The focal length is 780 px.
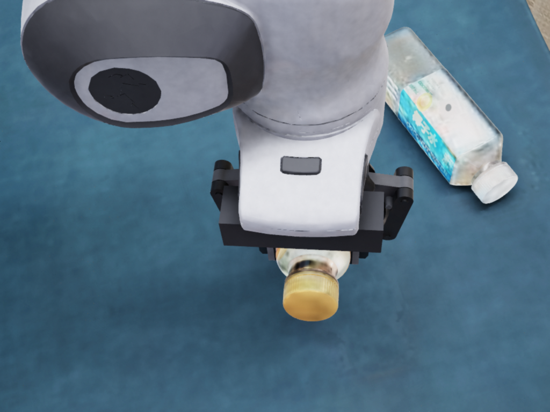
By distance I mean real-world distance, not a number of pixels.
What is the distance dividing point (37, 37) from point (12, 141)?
1.644 feet

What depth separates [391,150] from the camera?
0.778 meters

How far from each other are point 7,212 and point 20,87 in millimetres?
155

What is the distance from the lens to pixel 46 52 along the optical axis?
1.129ft

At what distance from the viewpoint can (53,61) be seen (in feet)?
1.132

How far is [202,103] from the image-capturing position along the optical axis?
36.4 cm

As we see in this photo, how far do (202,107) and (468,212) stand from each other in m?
0.435

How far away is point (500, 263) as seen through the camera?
28.07 inches

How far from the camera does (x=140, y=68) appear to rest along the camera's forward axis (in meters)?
0.341

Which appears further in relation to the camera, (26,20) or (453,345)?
(453,345)

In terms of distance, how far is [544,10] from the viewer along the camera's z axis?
3.561 ft

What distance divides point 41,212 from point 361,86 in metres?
0.469

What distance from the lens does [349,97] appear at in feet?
1.301

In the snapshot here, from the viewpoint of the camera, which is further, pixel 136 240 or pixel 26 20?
pixel 136 240

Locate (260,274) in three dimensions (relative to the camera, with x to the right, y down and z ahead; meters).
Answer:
(-0.013, 0.063, 0.724)

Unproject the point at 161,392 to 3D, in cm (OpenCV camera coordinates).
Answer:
(-9.8, 16.2, 67.7)

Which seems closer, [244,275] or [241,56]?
[241,56]
